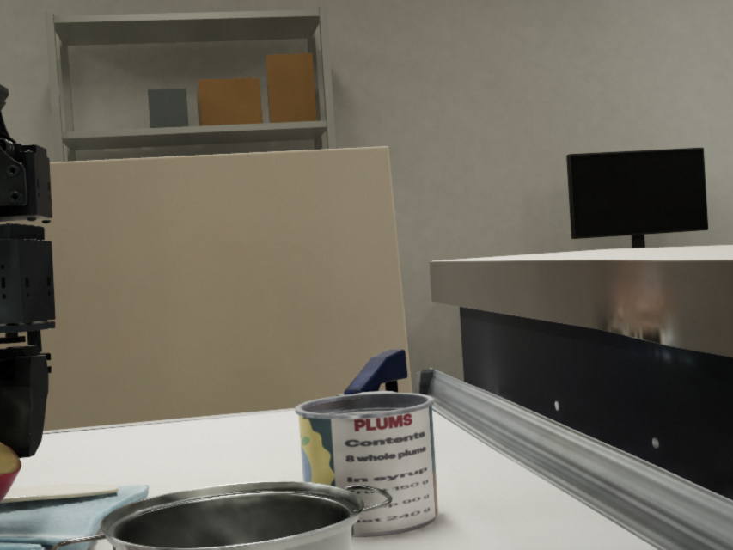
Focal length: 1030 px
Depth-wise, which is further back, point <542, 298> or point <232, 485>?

point <542, 298>

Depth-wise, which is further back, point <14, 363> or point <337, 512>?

point <14, 363>

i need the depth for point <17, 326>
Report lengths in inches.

17 inches

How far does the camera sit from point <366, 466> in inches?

18 inches

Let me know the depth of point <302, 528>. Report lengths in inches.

17 inches

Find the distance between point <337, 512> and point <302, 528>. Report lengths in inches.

1 inch

